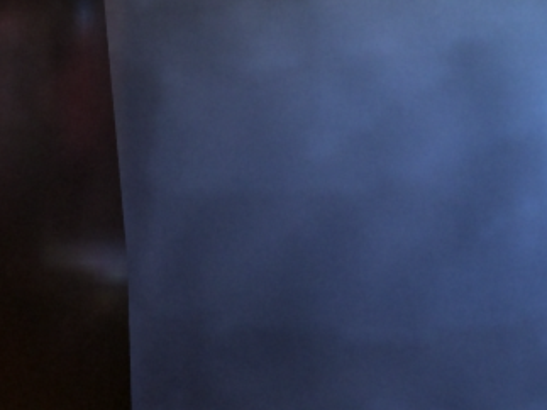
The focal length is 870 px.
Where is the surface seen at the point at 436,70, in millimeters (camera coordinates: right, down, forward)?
(24, -20, 124)

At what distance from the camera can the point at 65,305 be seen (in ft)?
0.464

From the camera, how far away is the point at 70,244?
5.50 inches

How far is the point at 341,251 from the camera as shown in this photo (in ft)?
0.414

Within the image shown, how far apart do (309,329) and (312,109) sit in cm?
3.2

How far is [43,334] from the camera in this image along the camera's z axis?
0.468 feet

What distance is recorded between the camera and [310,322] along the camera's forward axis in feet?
0.418

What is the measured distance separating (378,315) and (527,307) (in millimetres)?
22

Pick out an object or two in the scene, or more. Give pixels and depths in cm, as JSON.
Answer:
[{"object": "pale blue rectangular sheet", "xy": [405, 221], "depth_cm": 12.6}]

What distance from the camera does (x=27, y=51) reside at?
13.5cm

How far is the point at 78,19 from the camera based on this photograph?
133 mm

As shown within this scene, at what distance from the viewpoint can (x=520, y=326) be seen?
0.416 ft

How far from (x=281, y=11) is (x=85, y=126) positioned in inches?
1.41

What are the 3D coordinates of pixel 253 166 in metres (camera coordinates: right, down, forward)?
(-0.003, -0.006, 0.126)

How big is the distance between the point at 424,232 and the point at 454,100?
2.0 cm
